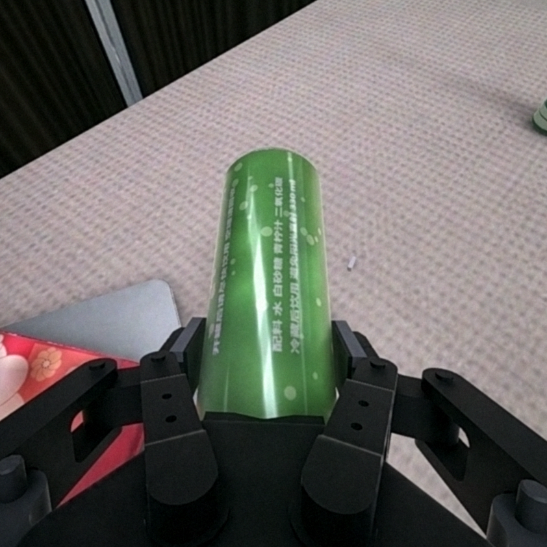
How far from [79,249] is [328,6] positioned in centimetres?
49.8

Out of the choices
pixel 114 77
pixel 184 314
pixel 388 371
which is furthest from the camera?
pixel 114 77

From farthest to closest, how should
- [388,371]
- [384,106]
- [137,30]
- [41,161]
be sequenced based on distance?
1. [137,30]
2. [384,106]
3. [41,161]
4. [388,371]

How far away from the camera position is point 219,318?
5.11 inches

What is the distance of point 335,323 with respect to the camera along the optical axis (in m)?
0.147

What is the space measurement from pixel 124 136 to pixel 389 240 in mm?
292

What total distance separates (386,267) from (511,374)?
0.106 m

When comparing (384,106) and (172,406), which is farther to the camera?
(384,106)

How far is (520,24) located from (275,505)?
638 mm

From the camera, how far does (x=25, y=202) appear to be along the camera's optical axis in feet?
0.974

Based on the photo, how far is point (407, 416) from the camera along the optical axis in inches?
4.13

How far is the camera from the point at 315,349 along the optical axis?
0.124m

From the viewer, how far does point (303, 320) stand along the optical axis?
0.126 meters

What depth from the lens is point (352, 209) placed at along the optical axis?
0.296 m

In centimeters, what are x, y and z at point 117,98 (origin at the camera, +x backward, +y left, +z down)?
(-83.3, 41.7, -46.8)

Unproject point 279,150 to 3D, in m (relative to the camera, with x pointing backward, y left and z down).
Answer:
(-0.165, -0.003, -0.063)

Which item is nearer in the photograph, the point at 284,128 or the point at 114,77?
the point at 284,128

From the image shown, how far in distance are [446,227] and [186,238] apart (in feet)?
0.732

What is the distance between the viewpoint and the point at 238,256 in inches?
5.45

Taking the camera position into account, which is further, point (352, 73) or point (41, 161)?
point (352, 73)

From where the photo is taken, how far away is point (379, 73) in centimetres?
39.7

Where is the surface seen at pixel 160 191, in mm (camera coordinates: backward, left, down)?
(-304, 108, -78)

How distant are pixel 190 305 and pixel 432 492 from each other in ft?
0.631
